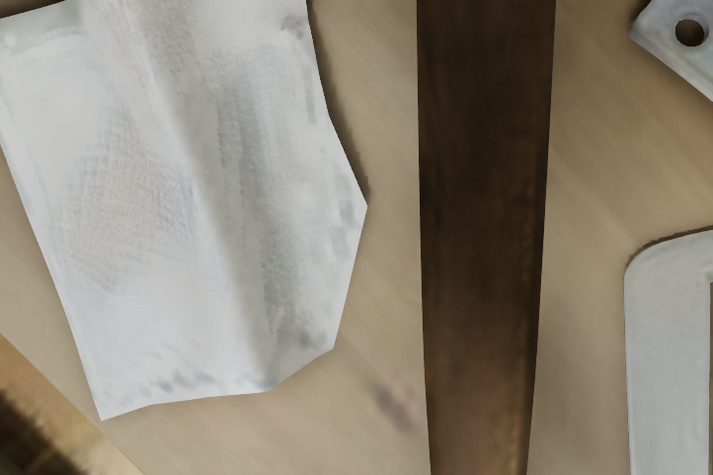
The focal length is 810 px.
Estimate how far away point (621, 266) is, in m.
0.291
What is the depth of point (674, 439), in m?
0.298
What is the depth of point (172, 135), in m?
0.249
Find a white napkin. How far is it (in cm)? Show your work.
Location: (238, 167)
Edge pixels: (34, 233), (340, 142)
Size in pixels = √((340 − 34)² + (233 − 142)²) = 319 px
Actual size ≈ 11.1 cm
Depth = focal length × actual size ÷ size in pixels = 810 × 11.1 ÷ 319 = 28.2 cm
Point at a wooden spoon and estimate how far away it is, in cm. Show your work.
Location: (471, 44)
Edge pixels: (422, 316), (539, 316)
Size in pixels = 539 − 422 = 117 px
Actual size ≈ 2.3 cm
Depth = focal length × actual size ÷ size in pixels = 810 × 2.3 ÷ 117 = 15.9 cm
